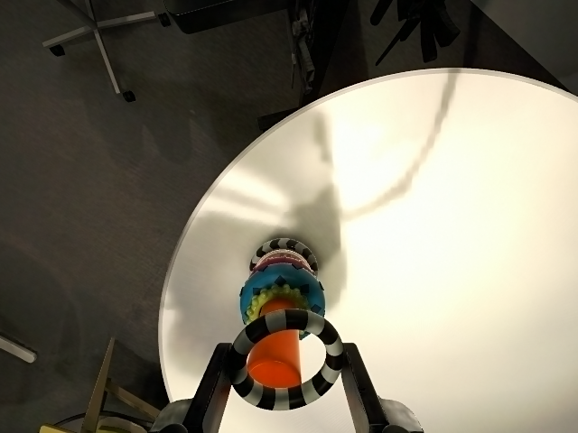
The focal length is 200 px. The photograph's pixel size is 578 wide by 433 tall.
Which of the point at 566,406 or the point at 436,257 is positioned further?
the point at 566,406

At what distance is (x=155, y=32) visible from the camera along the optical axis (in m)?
1.224

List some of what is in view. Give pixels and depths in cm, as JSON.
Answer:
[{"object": "blue ring", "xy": [318, 301], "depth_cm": 21.8}, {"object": "yellow-green ring", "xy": [264, 298], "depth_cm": 20.0}]

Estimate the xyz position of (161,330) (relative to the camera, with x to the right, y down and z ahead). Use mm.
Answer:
(-218, 195, 346)

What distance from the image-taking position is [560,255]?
0.326m

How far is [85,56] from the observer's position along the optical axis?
48.84 inches

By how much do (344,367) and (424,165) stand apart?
309 millimetres

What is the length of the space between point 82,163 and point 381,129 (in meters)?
1.836

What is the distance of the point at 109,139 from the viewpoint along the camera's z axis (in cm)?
131.5

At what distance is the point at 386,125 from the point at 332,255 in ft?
0.691

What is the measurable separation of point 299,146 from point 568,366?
60.6 centimetres

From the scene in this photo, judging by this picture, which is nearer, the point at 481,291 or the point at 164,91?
the point at 481,291

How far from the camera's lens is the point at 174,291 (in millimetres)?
335

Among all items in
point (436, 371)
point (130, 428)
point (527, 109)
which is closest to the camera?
point (527, 109)

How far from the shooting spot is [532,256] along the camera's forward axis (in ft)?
1.071

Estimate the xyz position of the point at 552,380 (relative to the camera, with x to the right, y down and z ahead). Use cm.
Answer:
(47.0, 29.2, 36.2)

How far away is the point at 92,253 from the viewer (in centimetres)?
143.2

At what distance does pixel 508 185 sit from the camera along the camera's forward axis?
1.014 ft
